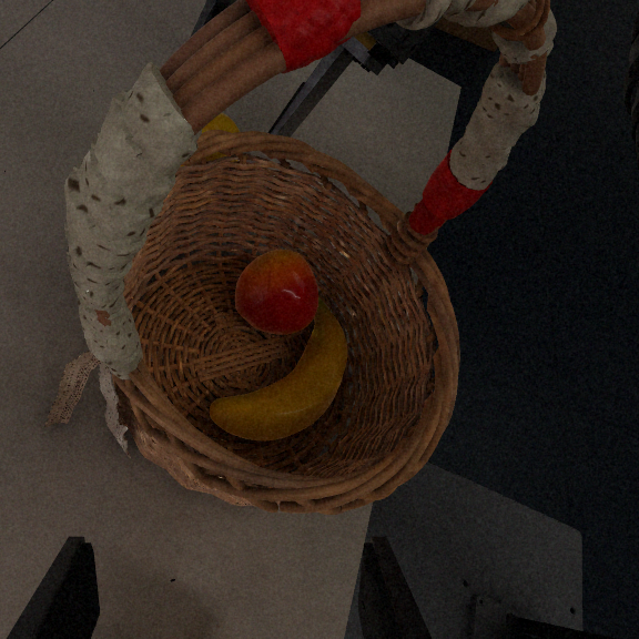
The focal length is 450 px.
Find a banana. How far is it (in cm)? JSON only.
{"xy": [280, 406], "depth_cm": 27.4}
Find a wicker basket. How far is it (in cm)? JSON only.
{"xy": [120, 172], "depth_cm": 9.6}
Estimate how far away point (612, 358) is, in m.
1.57
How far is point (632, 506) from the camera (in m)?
1.34
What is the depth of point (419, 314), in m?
0.26
